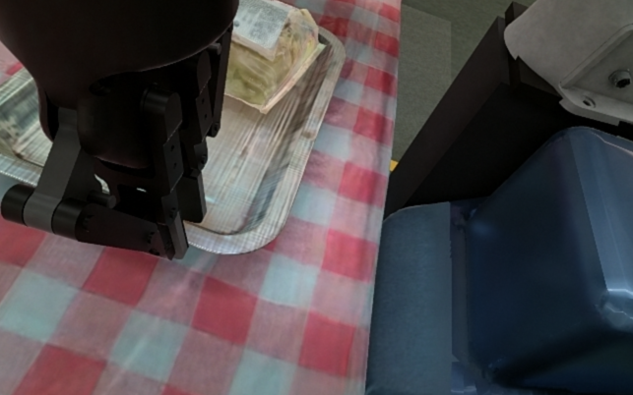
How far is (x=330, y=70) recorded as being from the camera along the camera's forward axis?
0.359 m

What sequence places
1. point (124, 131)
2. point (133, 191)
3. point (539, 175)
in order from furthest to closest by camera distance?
1. point (539, 175)
2. point (133, 191)
3. point (124, 131)

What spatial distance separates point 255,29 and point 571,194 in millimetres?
282

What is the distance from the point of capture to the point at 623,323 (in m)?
0.306

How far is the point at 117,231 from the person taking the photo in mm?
148

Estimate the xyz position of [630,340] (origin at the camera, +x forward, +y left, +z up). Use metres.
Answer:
(0.309, -0.208, -0.095)

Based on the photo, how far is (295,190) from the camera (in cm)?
26.9

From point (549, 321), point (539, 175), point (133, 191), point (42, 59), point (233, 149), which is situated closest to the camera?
point (42, 59)

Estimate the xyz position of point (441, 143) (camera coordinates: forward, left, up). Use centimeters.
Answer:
(58.8, -16.2, 7.0)

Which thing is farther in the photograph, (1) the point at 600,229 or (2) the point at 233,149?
(1) the point at 600,229

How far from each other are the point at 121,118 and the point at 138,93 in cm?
1.1

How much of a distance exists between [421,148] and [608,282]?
0.380m

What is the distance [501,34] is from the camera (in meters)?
0.533

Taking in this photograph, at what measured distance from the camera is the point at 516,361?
1.256 feet

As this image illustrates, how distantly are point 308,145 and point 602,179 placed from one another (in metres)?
0.246

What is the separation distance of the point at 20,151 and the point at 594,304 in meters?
0.381

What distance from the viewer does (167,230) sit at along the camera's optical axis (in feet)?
0.672

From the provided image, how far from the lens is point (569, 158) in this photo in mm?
395

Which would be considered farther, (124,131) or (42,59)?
(124,131)

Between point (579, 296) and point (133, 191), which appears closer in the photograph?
point (133, 191)

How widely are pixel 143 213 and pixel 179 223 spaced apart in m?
0.030

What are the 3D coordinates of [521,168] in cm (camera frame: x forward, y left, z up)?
(45.6, -20.4, 2.9)

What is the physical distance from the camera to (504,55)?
50.6cm
